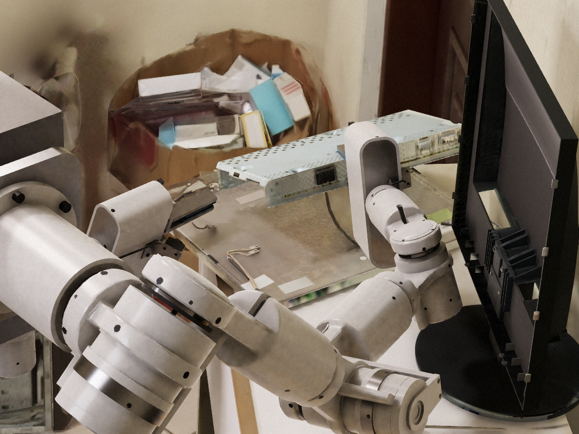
The camera's distance to the perforated metal chassis at (281, 184) comes out to 2.20 m.
The camera sees pixel (456, 380) at a depth of 2.04 m.
The camera is separated from the black monitor at (511, 140) by 2.08 m.
Pixel (513, 70) has a depth from the camera of 2.03 m.
Pixel (256, 142) sits 3.65 m from the camera.
Seen from the camera, pixel (381, 333) lies at a depth of 1.85 m.
From the lens, pixel (357, 267) is about 2.23 m away.
